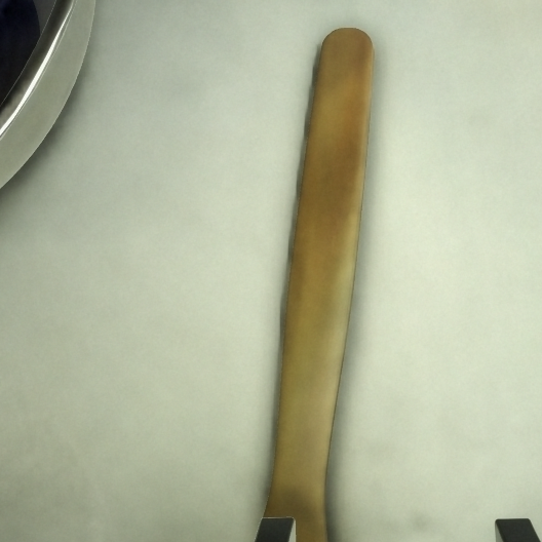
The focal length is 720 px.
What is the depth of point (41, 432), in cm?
28.7
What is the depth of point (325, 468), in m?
0.258
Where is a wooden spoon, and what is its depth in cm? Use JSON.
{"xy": [300, 416], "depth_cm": 25.9}
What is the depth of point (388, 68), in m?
0.290
